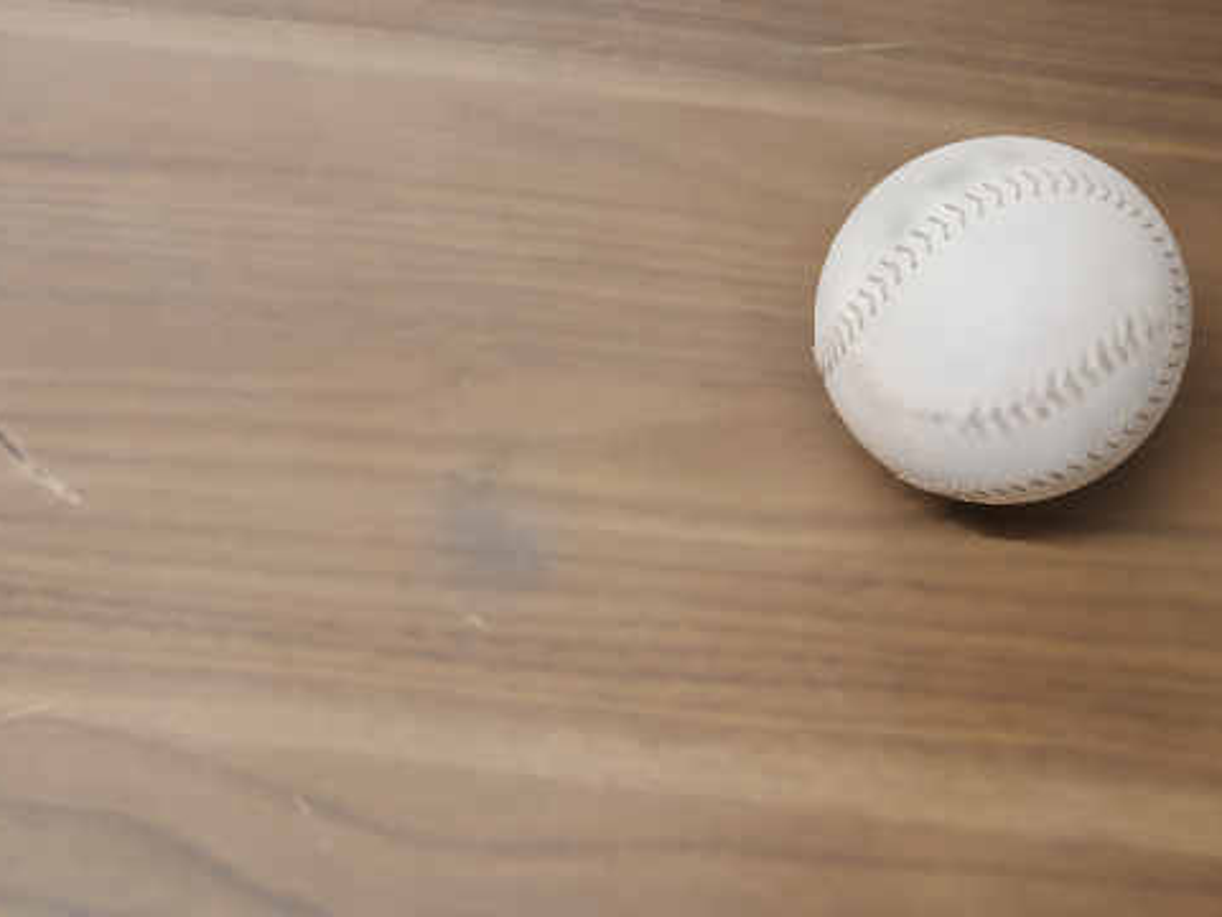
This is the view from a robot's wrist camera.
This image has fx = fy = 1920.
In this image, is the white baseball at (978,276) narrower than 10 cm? Yes
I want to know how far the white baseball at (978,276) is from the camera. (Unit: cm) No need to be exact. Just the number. 36
